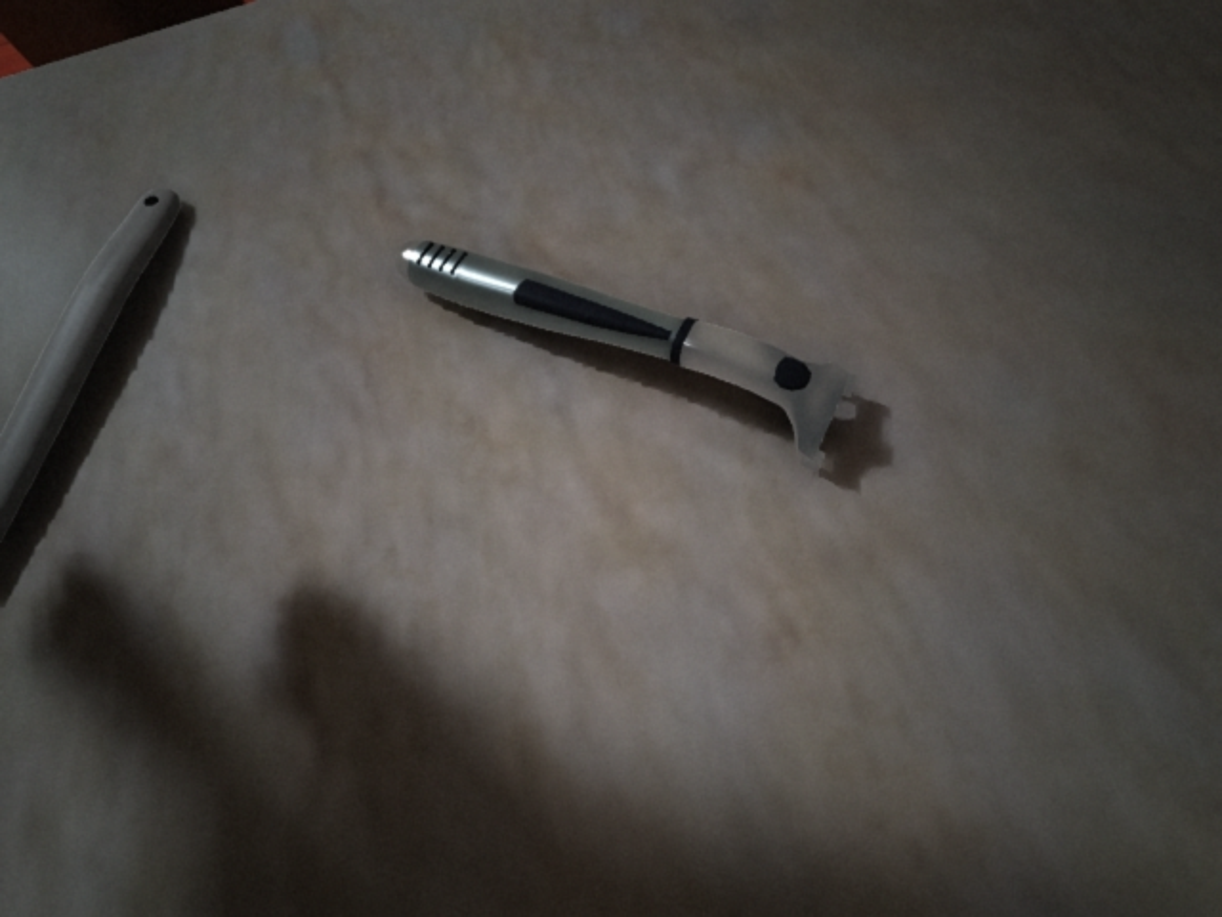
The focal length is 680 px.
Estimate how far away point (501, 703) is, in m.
0.14
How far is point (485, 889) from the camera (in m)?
0.12
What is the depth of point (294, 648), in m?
0.15
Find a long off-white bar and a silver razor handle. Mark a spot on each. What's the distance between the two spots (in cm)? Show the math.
Long off-white bar: pixel (115, 270), depth ~ 18.7 cm
Silver razor handle: pixel (758, 373), depth ~ 14.0 cm
Offset in the image plane ~ 17.0 cm
Depth offset = 18.7 - 14.0 = 4.7 cm
Distance = sqrt(offset in the image plane**2 + depth offset**2) = sqrt(17.0**2 + 4.7**2) = 17.6 cm
